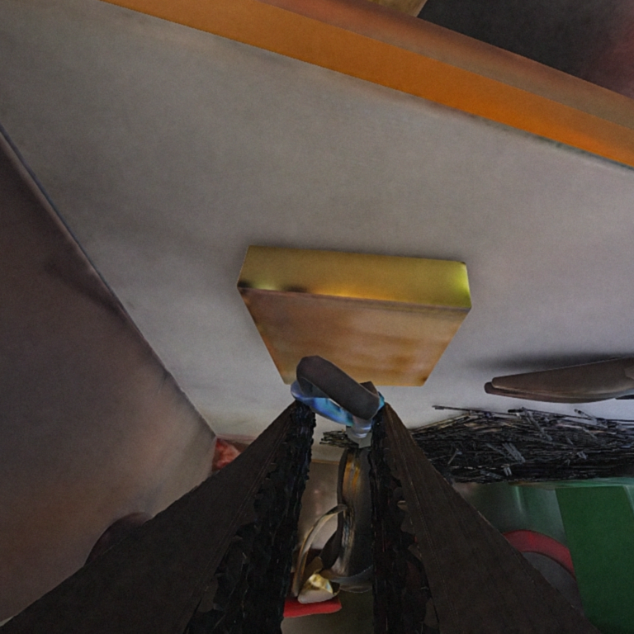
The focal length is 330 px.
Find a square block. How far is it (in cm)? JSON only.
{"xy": [405, 310], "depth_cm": 9.9}
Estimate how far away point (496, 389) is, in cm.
16.6
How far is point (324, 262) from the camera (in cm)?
10.2
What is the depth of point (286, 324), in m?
0.112
